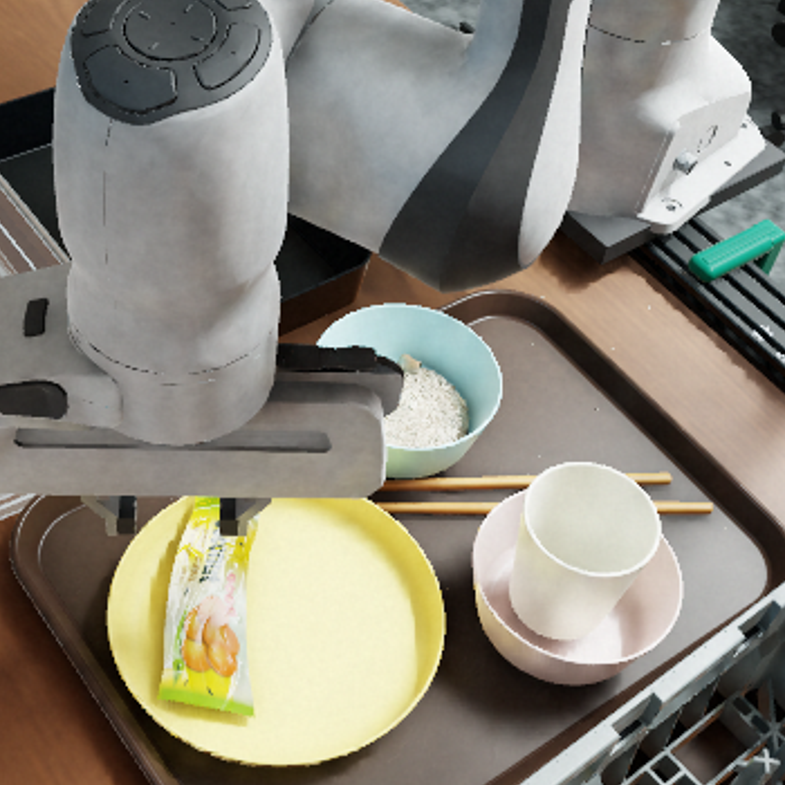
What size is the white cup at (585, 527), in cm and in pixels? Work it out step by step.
True span ≈ 10.1 cm
Edges: (518, 615), (626, 475)
Span in the image = √((626 − 518)² + (615 − 475)²) = 177 px
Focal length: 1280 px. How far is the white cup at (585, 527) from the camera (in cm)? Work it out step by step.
Distance = focal length × true span / span in the image = 1280 × 10.1 / 177 = 73.0 cm
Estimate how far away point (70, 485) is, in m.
0.605
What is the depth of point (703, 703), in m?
0.697
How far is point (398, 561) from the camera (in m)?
0.755
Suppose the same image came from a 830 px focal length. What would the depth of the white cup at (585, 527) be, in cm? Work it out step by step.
Distance = focal length × true span / span in the image = 830 × 10.1 / 177 = 47.4 cm
